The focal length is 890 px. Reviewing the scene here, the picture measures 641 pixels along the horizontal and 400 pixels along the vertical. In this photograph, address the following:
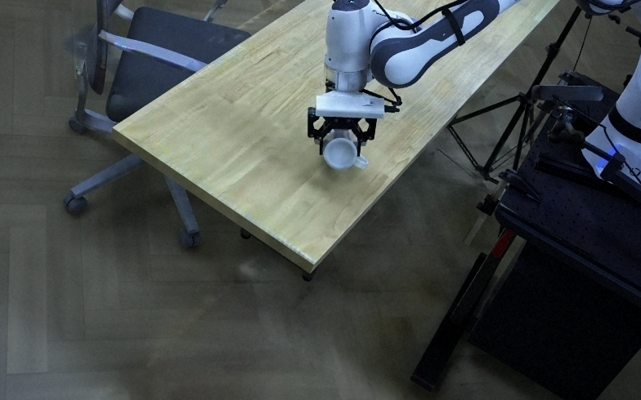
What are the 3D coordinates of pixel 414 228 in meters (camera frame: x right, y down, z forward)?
(0.307, 0.094, 2.892)

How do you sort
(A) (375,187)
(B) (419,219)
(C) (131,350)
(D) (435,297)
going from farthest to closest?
(B) (419,219) → (D) (435,297) → (C) (131,350) → (A) (375,187)

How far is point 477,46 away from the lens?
247.0cm

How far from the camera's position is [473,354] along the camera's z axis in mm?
2598

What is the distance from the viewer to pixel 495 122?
3.420 metres

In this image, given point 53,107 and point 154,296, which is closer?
point 154,296

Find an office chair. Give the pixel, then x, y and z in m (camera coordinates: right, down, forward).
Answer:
(164, 42), at (-0.432, -0.437, 2.488)

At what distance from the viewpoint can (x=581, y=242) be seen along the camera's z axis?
6.177 feet

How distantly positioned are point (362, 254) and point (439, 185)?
1.571 feet

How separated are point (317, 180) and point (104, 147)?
1.076 meters

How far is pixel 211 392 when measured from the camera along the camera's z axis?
7.489 feet

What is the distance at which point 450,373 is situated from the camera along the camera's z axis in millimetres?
2528

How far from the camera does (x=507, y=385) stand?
8.374 feet

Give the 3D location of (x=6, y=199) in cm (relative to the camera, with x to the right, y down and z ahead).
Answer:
(-87.5, -0.2, 252.7)

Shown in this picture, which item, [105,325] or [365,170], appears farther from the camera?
[105,325]

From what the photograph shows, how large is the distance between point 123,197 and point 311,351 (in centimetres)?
72.4

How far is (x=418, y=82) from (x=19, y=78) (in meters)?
1.348

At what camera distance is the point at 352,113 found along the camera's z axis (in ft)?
5.608
